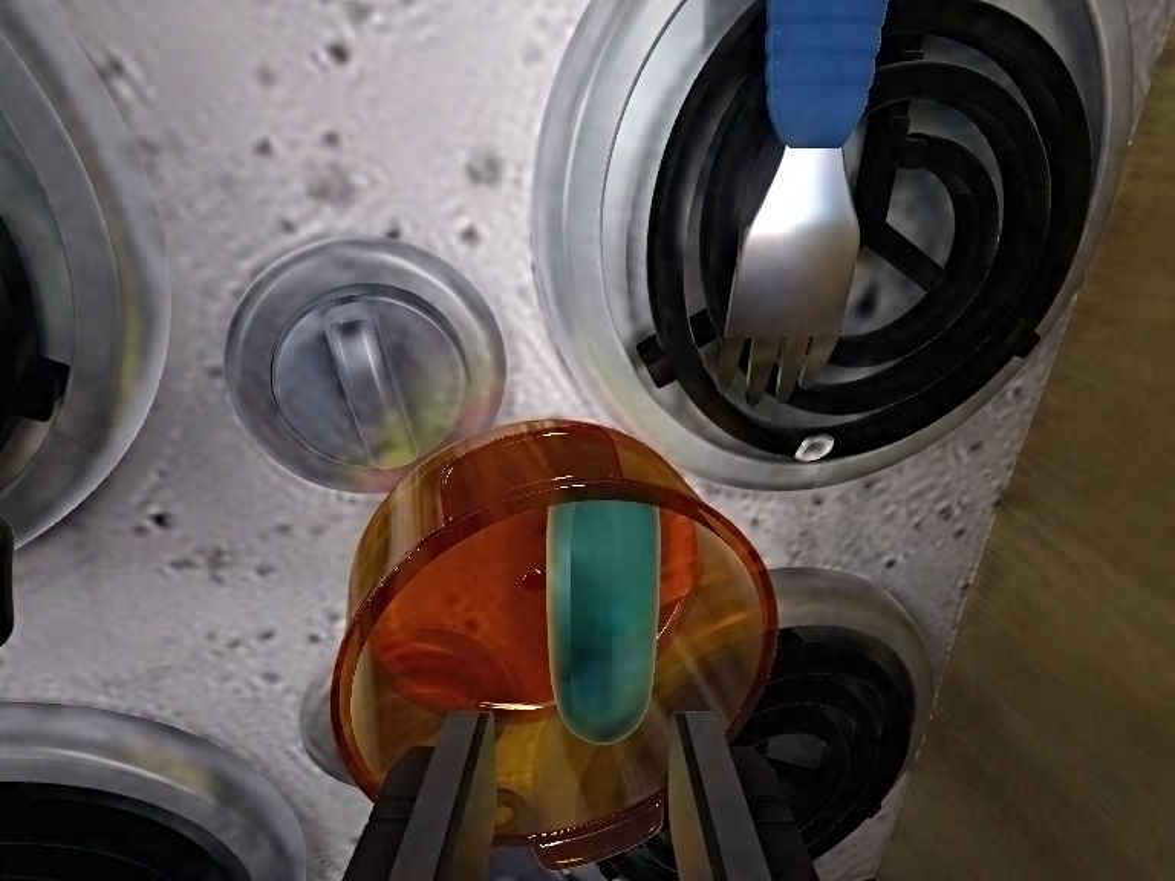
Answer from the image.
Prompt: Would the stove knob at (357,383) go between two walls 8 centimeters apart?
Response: Yes

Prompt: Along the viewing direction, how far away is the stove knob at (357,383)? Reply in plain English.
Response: The stove knob at (357,383) sits about 12.1 centimeters away.

